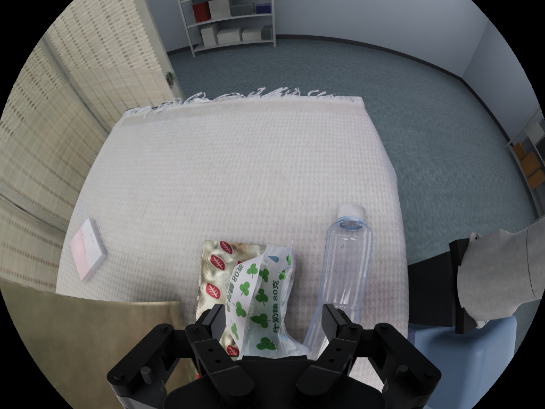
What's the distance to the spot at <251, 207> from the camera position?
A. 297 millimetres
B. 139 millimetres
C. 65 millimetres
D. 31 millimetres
A.
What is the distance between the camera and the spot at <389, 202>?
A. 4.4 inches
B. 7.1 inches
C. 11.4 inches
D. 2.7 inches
C.
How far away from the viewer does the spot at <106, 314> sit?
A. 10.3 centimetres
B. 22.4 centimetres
A.
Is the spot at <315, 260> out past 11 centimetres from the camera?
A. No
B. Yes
B.
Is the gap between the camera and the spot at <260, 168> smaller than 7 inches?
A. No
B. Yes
A.
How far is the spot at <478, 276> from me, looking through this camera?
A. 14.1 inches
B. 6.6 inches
B.
